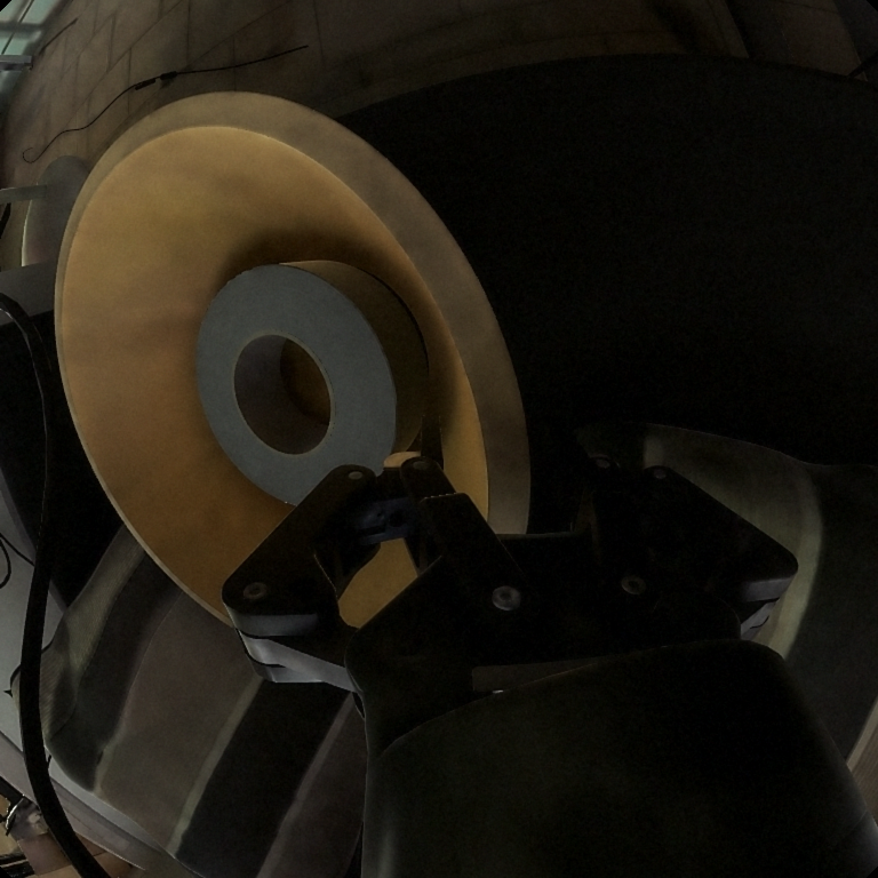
The lateral correction needed for point (839, 229) is to the right.
The lateral correction needed for point (767, 121) is to the right.
The lateral correction needed for point (209, 149) is to the left.
Seen from the wrist camera, point (767, 121) sits off the gripper axis vertically, at 17.8 centimeters up.
The forward distance from the fingertips along the gripper's axis to point (839, 229) is 3.3 centimeters.
The forward offset of point (767, 121) from the gripper's fingertips along the gripper's axis is 5.4 centimeters.
